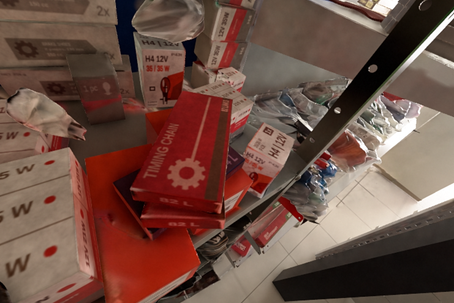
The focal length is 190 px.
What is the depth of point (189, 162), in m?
0.134
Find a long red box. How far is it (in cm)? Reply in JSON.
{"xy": [192, 178], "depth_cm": 12.4}
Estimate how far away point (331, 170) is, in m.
0.398
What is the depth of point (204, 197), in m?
0.115
